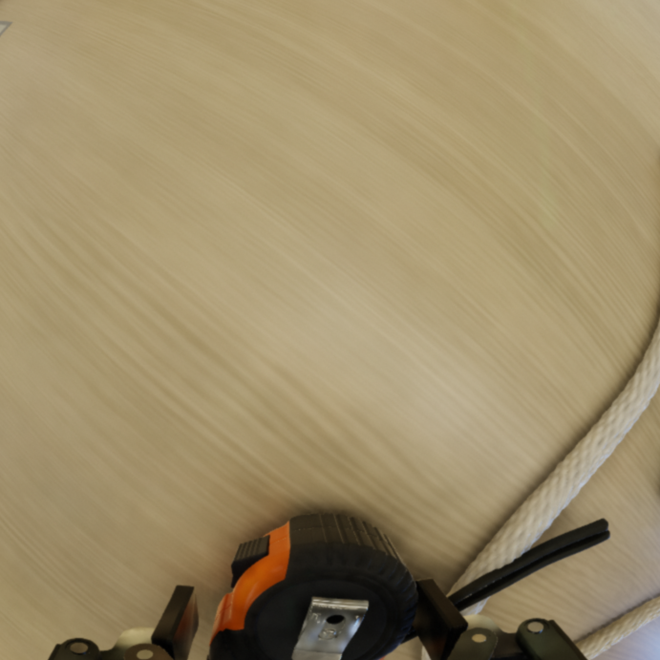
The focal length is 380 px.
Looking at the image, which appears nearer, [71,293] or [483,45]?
[71,293]

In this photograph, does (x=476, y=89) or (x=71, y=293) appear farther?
(x=476, y=89)

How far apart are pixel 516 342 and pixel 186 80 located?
0.623 feet

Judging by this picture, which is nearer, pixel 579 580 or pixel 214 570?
pixel 214 570

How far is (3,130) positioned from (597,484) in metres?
0.367

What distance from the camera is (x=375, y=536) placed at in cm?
12.6

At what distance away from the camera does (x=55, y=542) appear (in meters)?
0.125

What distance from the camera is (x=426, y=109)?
156 mm

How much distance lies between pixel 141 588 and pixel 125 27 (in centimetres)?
28.6

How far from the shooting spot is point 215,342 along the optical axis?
139 millimetres

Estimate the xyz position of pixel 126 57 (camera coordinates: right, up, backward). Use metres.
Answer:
(-0.098, 0.139, -0.139)

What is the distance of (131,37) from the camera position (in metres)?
0.140

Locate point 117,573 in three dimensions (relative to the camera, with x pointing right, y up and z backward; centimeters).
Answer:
(-9.1, -11.2, -12.8)

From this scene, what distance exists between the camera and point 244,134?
0.144m

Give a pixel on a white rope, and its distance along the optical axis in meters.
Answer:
(494, 557), 0.137 meters

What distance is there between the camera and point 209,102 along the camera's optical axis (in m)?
0.143

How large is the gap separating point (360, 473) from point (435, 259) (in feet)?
0.296

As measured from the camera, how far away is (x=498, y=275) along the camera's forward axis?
6.10 inches
